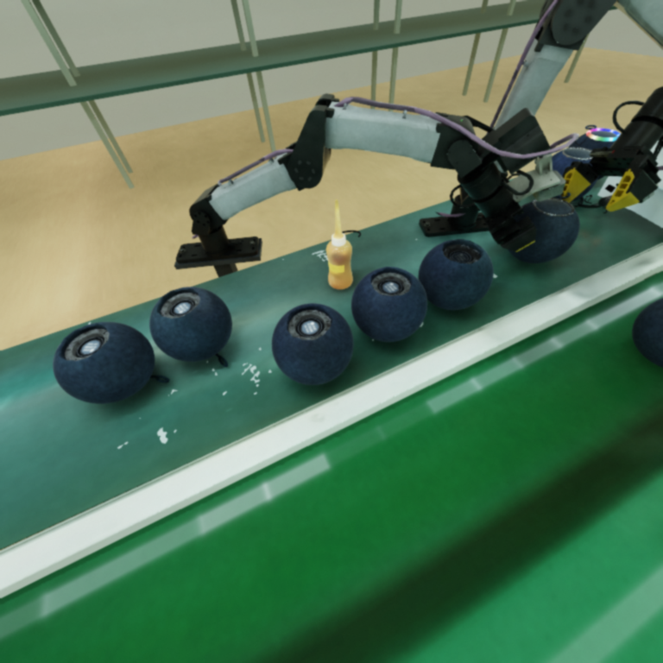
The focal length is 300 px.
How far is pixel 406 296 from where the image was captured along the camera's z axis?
0.465 metres

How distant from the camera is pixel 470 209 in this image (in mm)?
703

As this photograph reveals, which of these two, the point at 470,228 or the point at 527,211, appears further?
the point at 470,228

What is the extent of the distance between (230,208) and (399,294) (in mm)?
406

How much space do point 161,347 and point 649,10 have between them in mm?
888

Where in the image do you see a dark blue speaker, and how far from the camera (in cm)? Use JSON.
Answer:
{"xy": [179, 333], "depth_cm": 46.4}

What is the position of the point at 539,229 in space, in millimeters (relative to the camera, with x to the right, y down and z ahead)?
(406, -199, 585)

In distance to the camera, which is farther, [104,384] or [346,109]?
[346,109]

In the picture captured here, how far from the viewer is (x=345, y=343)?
1.454 ft

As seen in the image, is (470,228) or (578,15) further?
(470,228)

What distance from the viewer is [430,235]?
2.437ft

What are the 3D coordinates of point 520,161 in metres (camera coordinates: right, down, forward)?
(0.300, -0.269, 0.476)

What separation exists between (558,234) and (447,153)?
28.9 cm

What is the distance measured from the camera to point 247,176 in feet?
1.931

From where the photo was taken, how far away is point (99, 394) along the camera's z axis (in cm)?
44.1

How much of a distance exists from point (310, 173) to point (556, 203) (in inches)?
19.22

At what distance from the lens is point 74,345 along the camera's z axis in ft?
1.482

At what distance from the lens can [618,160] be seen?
21.33 inches
